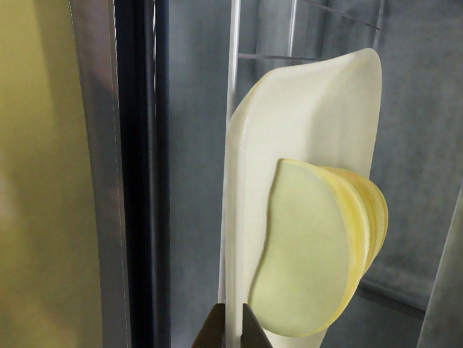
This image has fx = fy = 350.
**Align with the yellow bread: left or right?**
right

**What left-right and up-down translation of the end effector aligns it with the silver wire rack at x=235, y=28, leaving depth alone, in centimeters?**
right: 0.2 cm, then up: 8.1 cm

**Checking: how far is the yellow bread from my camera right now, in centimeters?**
approx. 10.4 cm

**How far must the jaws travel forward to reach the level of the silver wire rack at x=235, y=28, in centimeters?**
approx. 4.8 cm

